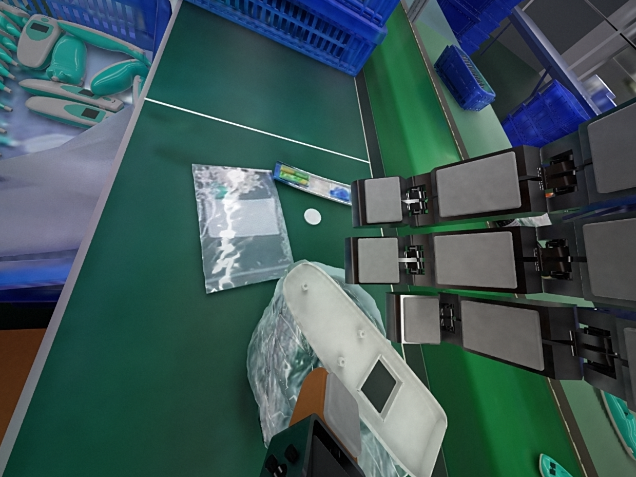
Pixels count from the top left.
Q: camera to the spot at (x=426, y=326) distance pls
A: 0.127 meters.
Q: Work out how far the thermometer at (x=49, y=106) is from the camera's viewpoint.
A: 0.363 meters.
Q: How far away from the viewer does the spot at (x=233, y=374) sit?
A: 0.210 meters.
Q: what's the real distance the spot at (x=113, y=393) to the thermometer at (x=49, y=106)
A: 0.492 meters.
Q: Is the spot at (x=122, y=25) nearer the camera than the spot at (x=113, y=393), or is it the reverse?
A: The spot at (x=113, y=393).
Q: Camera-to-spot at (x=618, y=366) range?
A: 0.080 meters.
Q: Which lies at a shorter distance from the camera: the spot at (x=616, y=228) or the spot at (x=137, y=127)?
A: The spot at (x=616, y=228).
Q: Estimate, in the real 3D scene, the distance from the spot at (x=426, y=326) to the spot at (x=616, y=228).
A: 0.087 meters.
